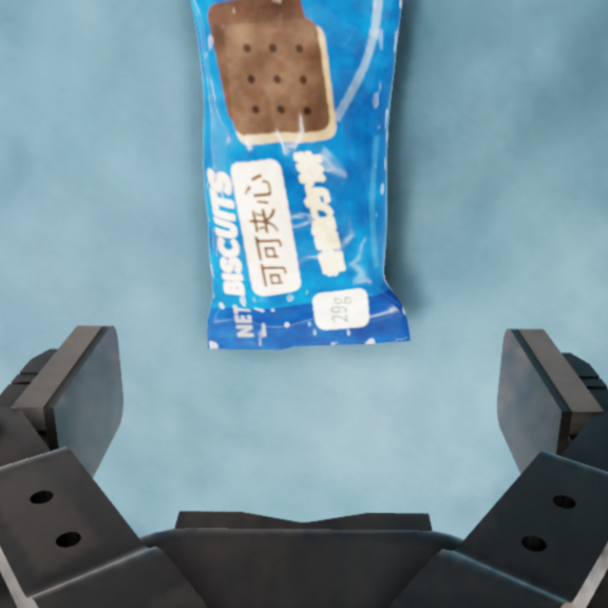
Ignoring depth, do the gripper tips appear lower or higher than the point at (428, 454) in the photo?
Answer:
higher
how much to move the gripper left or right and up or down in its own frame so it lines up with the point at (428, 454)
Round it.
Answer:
4 cm to the right, then 7 cm down
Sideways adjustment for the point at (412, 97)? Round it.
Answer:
3 cm to the right
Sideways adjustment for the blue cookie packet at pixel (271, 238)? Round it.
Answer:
1 cm to the left
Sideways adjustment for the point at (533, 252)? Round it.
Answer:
7 cm to the right
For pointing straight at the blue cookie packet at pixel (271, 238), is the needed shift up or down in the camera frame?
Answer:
up
